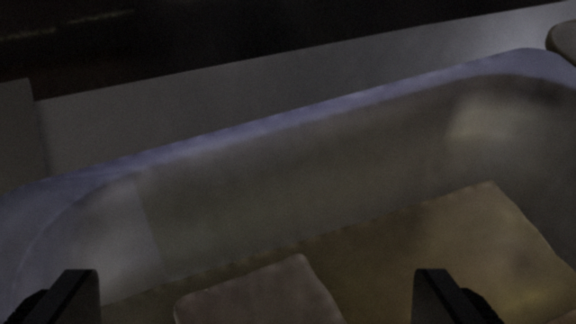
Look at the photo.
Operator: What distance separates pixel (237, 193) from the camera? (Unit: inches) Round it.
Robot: 11 inches
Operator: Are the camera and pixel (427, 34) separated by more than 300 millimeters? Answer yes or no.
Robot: Yes
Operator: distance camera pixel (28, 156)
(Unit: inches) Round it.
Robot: 15 inches
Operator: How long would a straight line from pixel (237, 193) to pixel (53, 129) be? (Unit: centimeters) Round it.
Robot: 19 centimeters
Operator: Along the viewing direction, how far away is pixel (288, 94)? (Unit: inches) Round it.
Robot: 17 inches
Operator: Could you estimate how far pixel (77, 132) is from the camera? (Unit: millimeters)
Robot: 406 millimeters
